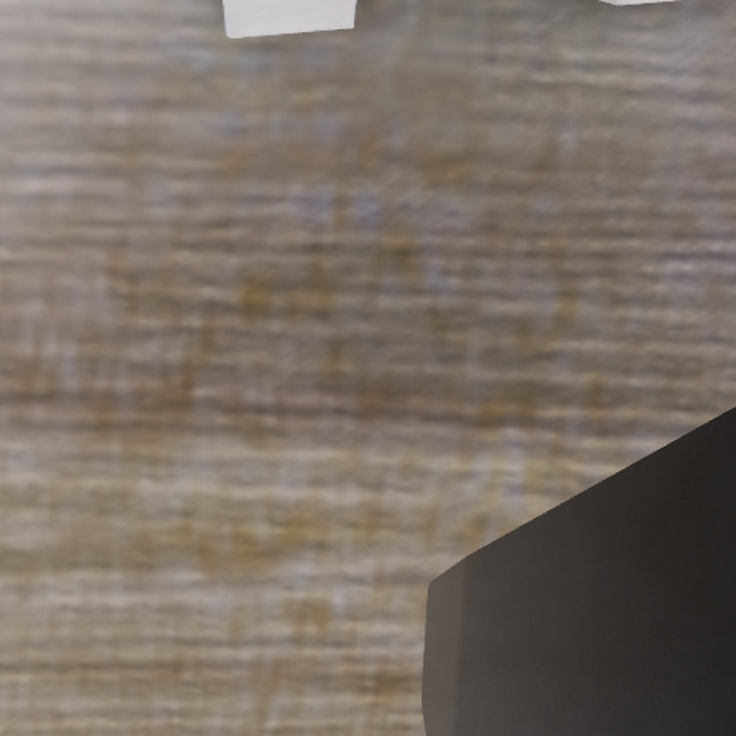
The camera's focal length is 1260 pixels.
Operator: I need to know if pixel (x=289, y=66) is closer than 33 centimetres to the camera. Answer yes or no.
Robot: yes
Operator: I need to know if pixel (x=397, y=681) is closer than 50 centimetres to the camera. Answer yes or no.
Robot: yes
Operator: I need to know if pixel (x=258, y=132) is closer than 7.4 centimetres to the camera. Answer yes or no.
Robot: no
